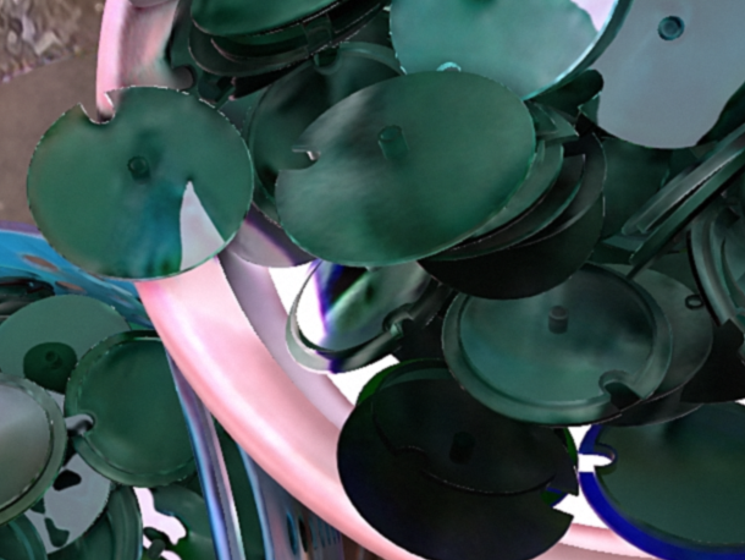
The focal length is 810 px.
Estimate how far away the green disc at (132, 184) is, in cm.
27.5
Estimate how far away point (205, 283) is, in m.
0.307
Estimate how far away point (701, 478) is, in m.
0.259
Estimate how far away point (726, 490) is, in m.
0.254
